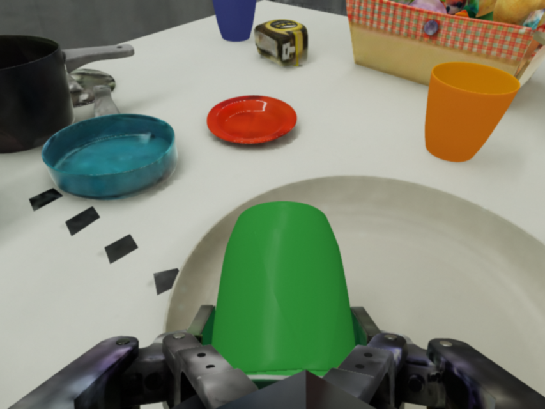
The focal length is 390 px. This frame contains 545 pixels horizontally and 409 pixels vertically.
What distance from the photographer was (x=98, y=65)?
0.576 m

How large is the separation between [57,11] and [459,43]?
2.594ft

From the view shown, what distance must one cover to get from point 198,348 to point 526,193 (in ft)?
1.161

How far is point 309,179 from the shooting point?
306mm

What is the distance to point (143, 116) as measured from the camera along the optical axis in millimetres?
404

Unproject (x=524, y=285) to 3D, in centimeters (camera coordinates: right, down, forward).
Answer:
(16.9, 5.4, 26.1)

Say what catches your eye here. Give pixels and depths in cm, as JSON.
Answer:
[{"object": "orange cup", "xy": [453, 109], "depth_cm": 35.5}, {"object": "small red plate", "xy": [231, 113], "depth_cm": 45.6}, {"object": "tape measure", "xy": [291, 48], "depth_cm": 57.0}, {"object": "teal frying pan", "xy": [105, 167], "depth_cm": 37.2}]

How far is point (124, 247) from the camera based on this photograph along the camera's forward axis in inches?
11.65

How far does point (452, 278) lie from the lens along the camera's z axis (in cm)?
27.5

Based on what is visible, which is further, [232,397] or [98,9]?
[98,9]

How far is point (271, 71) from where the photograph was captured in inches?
22.56

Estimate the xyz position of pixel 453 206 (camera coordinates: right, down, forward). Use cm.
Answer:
(13.8, 0.2, 29.6)

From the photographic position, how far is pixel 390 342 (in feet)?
0.456

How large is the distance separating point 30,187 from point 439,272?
0.348 m

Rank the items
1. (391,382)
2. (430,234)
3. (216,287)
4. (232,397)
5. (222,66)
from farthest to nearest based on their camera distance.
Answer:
(222,66) > (430,234) > (216,287) > (391,382) > (232,397)

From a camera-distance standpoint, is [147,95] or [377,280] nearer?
[377,280]

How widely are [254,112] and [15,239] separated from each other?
27.2 cm

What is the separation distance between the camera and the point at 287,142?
419mm
